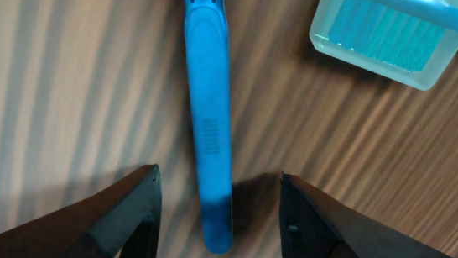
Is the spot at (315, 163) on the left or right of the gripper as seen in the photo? Right.
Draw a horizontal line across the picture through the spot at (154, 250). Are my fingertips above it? Yes.
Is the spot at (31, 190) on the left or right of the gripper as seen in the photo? Left.
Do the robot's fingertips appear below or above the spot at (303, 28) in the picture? Below.
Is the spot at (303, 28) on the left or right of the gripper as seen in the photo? Right.
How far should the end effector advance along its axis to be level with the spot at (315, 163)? 0.4 in.
